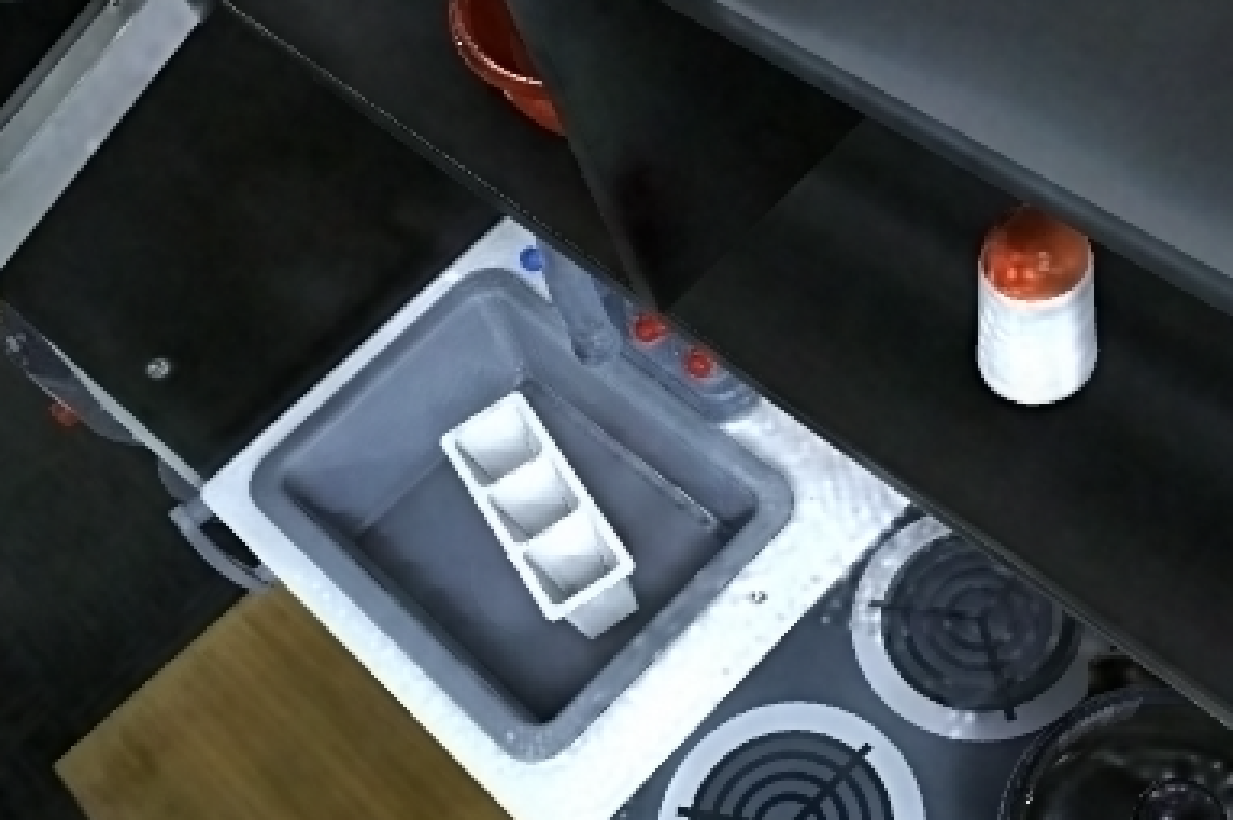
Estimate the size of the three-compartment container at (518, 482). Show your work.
Real span ≈ 13.6 cm
Edges: (475, 416), (613, 623)
Apparent span = √((613 − 475)² + (623 − 416)²) = 249 px
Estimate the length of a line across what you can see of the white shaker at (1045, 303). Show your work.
Real span ≈ 3.1 cm
Edges: (978, 303), (1094, 303)
Apparent span = 1094 − 978 = 116 px
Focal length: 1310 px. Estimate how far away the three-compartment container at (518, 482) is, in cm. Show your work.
Depth = focal length × real span ÷ apparent span = 1310 × 13.6 ÷ 249 = 71.6 cm
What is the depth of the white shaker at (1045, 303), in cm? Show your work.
Depth = focal length × real span ÷ apparent span = 1310 × 3.1 ÷ 116 = 35.0 cm
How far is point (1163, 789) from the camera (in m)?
0.445
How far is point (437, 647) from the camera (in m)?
0.627
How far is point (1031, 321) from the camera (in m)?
0.353
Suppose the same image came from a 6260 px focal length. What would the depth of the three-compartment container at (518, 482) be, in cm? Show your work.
Depth = focal length × real span ÷ apparent span = 6260 × 13.6 ÷ 249 = 341.9 cm
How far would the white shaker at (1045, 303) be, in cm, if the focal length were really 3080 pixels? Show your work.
Depth = focal length × real span ÷ apparent span = 3080 × 3.1 ÷ 116 = 82.3 cm
